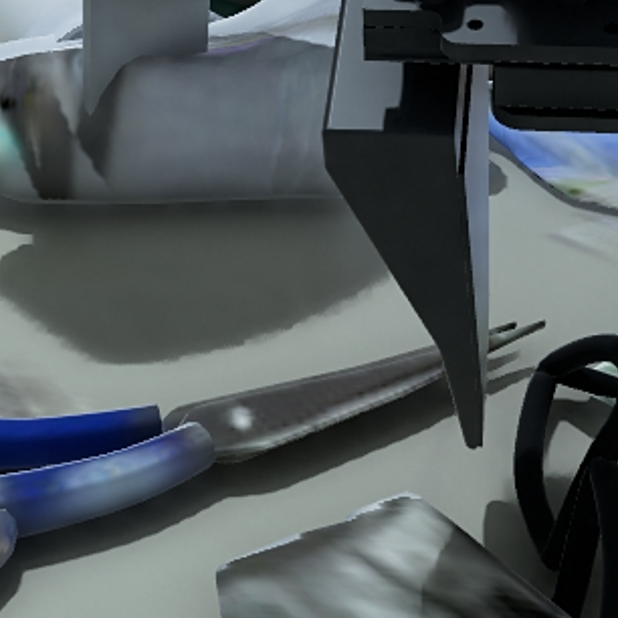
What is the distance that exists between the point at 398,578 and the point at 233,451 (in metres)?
0.06

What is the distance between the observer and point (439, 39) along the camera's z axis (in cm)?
29.6

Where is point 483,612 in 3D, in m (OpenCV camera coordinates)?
(0.027, 0.048, 0.307)

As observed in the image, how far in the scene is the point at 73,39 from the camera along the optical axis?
1.720 feet

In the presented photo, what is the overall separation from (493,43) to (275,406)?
11.7 centimetres

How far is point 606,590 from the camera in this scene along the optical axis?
12.01 inches

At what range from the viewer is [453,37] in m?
0.29

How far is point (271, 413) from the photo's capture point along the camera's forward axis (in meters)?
0.38

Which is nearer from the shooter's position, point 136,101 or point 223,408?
point 223,408

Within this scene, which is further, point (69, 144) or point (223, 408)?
point (69, 144)

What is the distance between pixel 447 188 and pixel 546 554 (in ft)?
0.23

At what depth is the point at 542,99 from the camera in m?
0.30

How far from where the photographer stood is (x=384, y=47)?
30.0 centimetres

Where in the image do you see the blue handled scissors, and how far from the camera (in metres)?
[59, 495], 0.354 metres

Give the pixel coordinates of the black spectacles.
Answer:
(588, 511)

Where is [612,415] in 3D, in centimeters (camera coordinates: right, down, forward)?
(5.4, 1.9, 34.8)

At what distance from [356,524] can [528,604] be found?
3.6 centimetres

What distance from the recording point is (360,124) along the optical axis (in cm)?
30.4

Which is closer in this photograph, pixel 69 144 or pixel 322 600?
pixel 322 600
